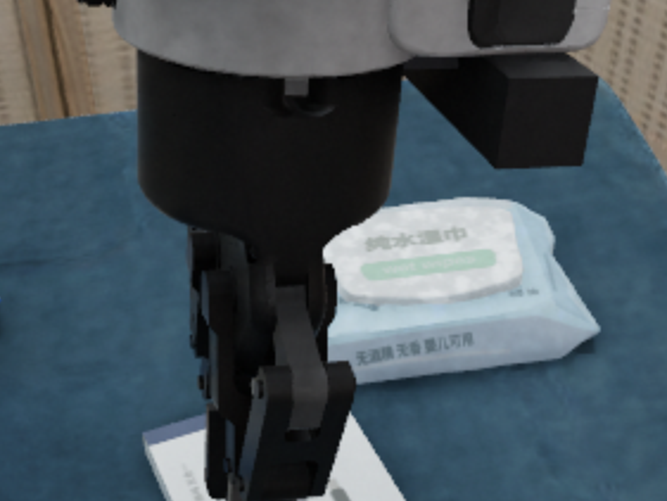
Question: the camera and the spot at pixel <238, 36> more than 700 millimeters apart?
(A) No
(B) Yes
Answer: A

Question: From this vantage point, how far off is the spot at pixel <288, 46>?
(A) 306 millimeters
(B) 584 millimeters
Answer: A

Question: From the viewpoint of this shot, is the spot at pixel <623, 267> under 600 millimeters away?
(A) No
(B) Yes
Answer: A

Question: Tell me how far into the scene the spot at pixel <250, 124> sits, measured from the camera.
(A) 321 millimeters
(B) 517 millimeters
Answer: A

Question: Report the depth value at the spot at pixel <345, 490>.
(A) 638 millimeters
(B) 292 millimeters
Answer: A

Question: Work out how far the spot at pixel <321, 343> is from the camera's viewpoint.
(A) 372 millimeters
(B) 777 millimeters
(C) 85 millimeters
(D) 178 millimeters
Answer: A

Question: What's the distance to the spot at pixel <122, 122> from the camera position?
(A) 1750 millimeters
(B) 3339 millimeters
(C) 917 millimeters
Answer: C

